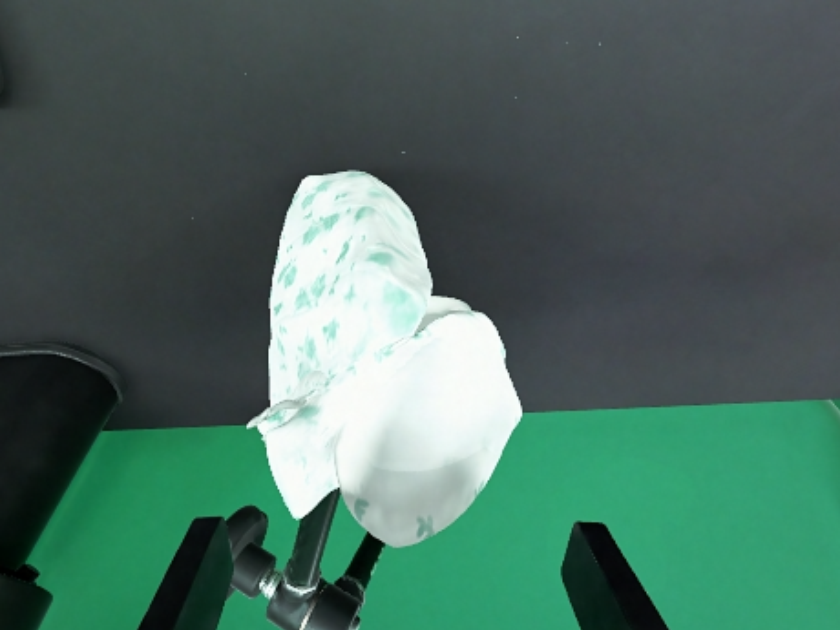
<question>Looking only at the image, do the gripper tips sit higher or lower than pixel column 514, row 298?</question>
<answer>The gripper tips are lower in the image.</answer>
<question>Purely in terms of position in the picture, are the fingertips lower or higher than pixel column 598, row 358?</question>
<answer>In the picture, the fingertips appear lower than pixel column 598, row 358.</answer>
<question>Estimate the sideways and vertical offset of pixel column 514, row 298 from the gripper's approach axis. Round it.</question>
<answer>It's 12 cm right and 4 cm down in the gripper's frame.</answer>
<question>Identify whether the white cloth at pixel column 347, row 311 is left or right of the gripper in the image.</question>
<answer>It's left for the white cloth.</answer>
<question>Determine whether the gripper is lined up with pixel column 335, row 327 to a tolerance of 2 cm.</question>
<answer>No</answer>
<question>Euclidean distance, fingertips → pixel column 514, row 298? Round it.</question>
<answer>Distance is 29 cm.</answer>
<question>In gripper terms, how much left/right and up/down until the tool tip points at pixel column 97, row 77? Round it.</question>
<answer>Shift 18 cm left and 13 cm up.</answer>
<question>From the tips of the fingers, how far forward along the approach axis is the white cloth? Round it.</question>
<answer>Approx. 7 cm.</answer>
